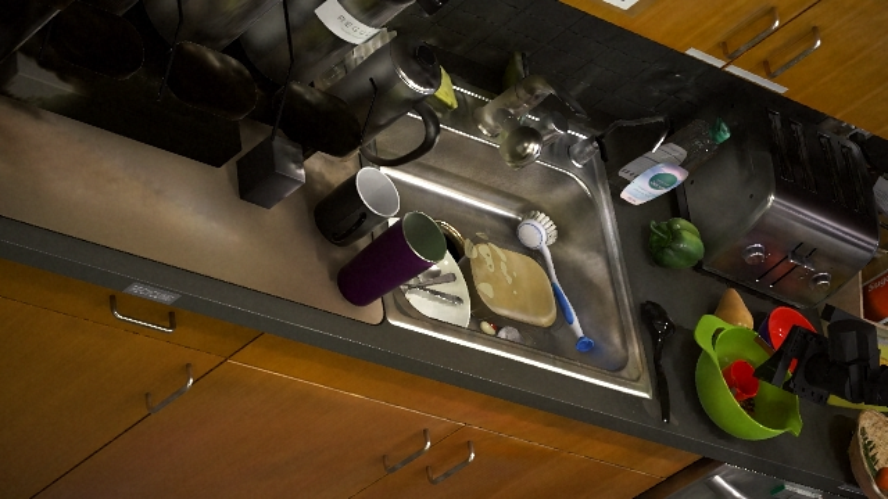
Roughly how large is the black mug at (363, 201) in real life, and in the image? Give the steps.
Real size ≈ 12.6 cm
Opposite edges: (321, 232), (392, 181)
Size in the image = √((392 - 321)² + (232 - 181)²) = 87 px
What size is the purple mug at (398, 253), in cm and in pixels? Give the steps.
Real size ≈ 16.8 cm
Opposite edges: (341, 292), (438, 227)
Size in the image = √((438 - 341)² + (292 - 227)²) = 117 px
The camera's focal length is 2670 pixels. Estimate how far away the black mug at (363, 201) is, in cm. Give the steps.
Distance from the camera = focal length × real size / size in the image = 2670 × 12.6 / 87 = 386.7 cm
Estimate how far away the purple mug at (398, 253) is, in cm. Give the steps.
Distance from the camera = focal length × real size / size in the image = 2670 × 16.8 / 117 = 383.4 cm
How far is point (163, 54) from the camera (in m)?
3.697
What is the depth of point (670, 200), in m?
4.504
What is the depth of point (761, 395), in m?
4.347
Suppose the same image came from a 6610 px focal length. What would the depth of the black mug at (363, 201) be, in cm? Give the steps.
Distance from the camera = focal length × real size / size in the image = 6610 × 12.6 / 87 = 957.3 cm
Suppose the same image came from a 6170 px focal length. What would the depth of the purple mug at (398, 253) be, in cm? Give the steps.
Distance from the camera = focal length × real size / size in the image = 6170 × 16.8 / 117 = 885.9 cm
